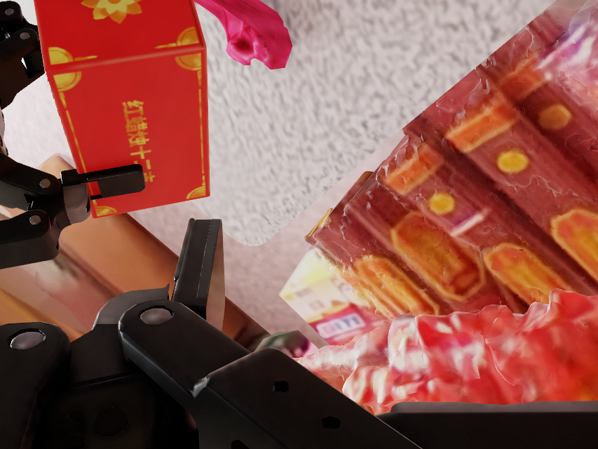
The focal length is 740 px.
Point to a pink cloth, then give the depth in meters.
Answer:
(246,43), 0.605 meters

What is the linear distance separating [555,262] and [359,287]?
0.490 metres

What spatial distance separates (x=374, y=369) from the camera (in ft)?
2.308

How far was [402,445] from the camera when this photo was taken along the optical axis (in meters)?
0.083

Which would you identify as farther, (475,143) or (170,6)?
(475,143)

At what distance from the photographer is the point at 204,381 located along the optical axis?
0.316 feet

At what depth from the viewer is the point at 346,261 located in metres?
1.361

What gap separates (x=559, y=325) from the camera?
0.536m

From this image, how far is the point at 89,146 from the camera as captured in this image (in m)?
0.330

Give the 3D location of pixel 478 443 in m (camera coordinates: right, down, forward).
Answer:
(0.023, 0.028, 0.093)

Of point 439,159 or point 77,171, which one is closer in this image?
point 77,171

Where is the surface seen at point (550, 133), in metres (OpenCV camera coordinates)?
(0.336, -0.121, 0.988)

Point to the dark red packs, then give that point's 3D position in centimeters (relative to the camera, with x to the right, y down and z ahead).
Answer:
(544, 171), at (33.3, -7.2, 100.6)

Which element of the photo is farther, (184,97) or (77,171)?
(77,171)

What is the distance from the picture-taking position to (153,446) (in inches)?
4.64

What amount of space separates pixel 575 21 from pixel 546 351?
0.470 meters

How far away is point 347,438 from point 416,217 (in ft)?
3.743

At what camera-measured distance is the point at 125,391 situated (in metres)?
0.110

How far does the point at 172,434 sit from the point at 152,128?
230 mm
